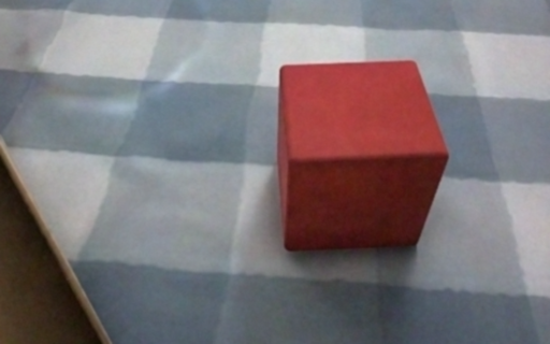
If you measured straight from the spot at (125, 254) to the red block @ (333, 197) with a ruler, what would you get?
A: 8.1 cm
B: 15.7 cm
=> A
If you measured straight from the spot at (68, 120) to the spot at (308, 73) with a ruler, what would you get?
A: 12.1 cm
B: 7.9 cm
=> A
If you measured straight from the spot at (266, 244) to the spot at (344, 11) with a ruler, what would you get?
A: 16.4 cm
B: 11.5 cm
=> A
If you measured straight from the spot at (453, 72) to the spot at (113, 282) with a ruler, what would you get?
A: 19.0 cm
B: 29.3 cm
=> A
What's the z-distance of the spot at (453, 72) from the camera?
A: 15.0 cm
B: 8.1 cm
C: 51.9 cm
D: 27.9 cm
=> D
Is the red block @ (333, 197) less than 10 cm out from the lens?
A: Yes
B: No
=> B
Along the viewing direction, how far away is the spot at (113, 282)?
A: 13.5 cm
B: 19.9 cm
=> B
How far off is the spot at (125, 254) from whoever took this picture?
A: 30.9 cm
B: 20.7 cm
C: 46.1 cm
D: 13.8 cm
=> B
